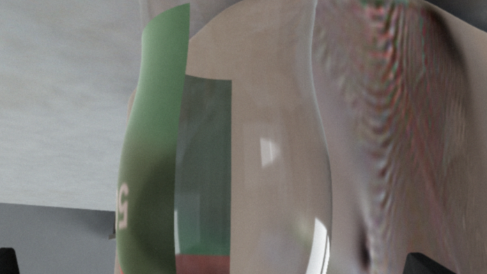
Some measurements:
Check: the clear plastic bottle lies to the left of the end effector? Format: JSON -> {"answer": false}
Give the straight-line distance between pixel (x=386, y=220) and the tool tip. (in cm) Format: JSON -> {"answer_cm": 12.5}
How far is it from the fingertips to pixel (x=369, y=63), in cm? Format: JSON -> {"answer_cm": 16.3}
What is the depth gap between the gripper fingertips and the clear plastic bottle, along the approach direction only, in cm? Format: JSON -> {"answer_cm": 1.2}
